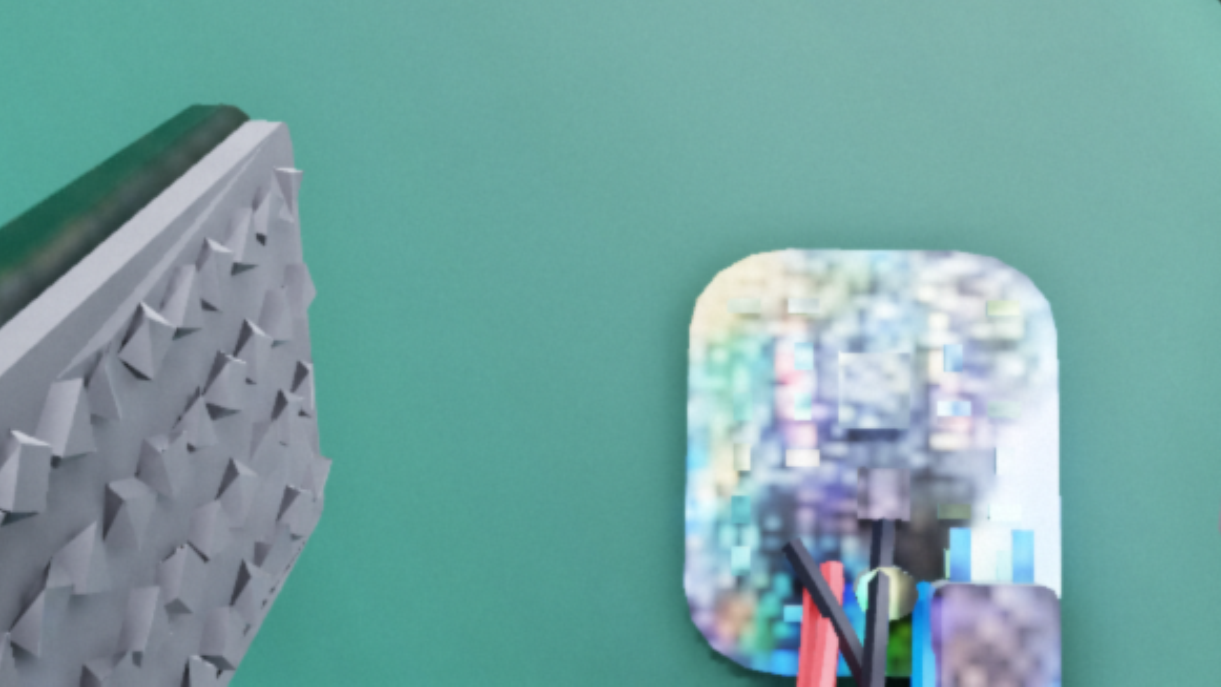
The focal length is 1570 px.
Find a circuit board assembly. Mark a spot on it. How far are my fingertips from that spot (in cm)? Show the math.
Where the fingertips would meet: pixel (773, 330), depth ≈ 9.1 cm
Circuit board assembly: pixel (835, 517), depth ≈ 15.5 cm
Ahead = object depth − fingertip depth = 15.5 − 9.1 = 6.4 cm
Right of the fingertips ≈ 0.7 cm
Down from the fingertips ≈ 2.3 cm
Total distance = √(ahead² + right² + down²) = √(6.4² + 0.7² + 2.3²) = 6.8 cm
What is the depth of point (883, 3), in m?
0.165
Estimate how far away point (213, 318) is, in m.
0.076
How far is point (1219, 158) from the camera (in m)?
0.163
